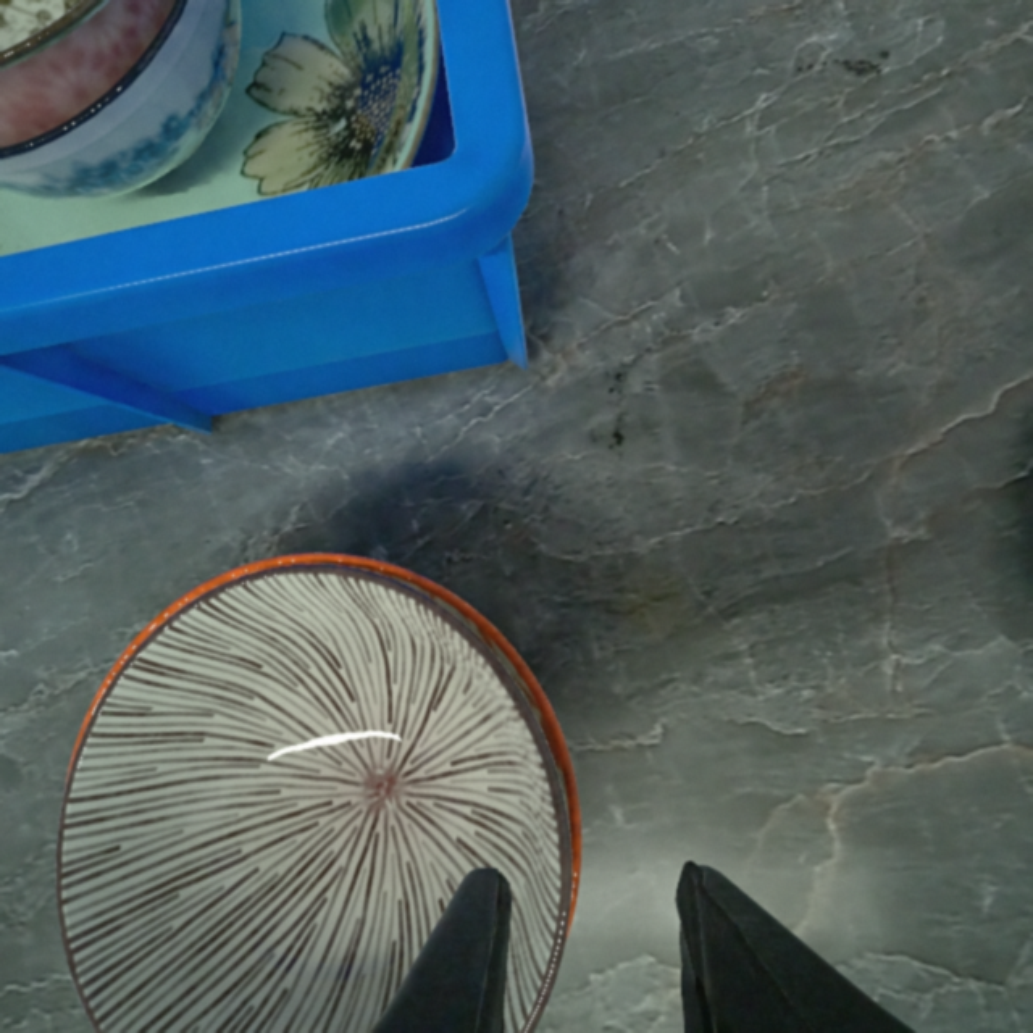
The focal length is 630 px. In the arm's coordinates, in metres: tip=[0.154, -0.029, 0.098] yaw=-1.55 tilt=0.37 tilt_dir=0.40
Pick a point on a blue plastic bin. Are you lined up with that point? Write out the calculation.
Blue plastic bin: pixel (234, 291)
Where the gripper would land: (596, 737)
Error right in the picture ≈ -0.063 m
Error up in the picture ≈ 0.095 m
Picture right, in the arm's axes = (cos(yaw), sin(yaw)) = (cos(-1.55), sin(-1.55)) = (0.021, -1.000)
Picture up, in the arm's axes = (-sin(yaw), cos(yaw)) = (1.000, 0.021)
Move = error right × picture right + error up × picture up = -0.063 × (0.021, -1.000) + 0.095 × (1.000, 0.021) = (0.094, 0.065) m
New position = tip + move = (0.154, -0.029) + (0.094, 0.065) = (0.248, 0.036) m
Length of the move = √(0.094² + 0.065²) = 0.114 m
Lined up (within 0.02 m)? 0.114 ≥ 0.02, so no
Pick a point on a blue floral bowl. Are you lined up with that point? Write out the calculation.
Blue floral bowl: pixel (173, 76)
Where the gripper would land: (596, 737)
Error right in the picture ≈ -0.104 m
Error up in the picture ≈ 0.173 m
Picture right, in the arm's axes = (cos(yaw), sin(yaw)) = (cos(-1.55), sin(-1.55)) = (0.021, -1.000)
Picture up, in the arm's axes = (-sin(yaw), cos(yaw)) = (1.000, 0.021)
Move = error right × picture right + error up × picture up = -0.104 × (0.021, -1.000) + 0.173 × (1.000, 0.021) = (0.171, 0.108) m
New position = tip + move = (0.154, -0.029) + (0.171, 0.108) = (0.325, 0.079) m
Length of the move = √(0.171² + 0.108²) = 0.202 m
Lined up (within 0.02 m)? 0.202 ≥ 0.02, so no
